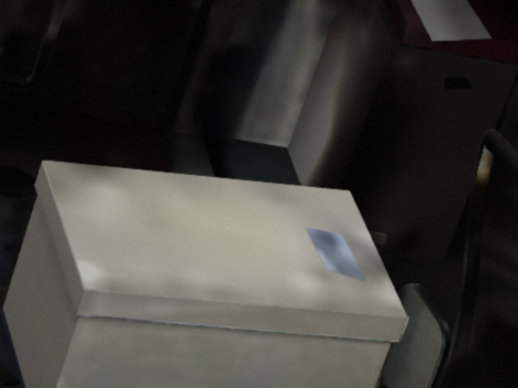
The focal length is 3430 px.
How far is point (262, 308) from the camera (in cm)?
452.3
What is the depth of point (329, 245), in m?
4.704
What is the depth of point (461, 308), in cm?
524.2
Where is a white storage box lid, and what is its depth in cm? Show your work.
Pixel: (179, 251)
Edge pixels: (50, 236), (385, 270)
Size in the image = √((385 − 50)² + (270 − 236)²) = 337 px
Physical size ≈ 47.7 cm
Depth = focal length × physical size ÷ size in the image = 3430 × 47.7 ÷ 337 = 485.5 cm
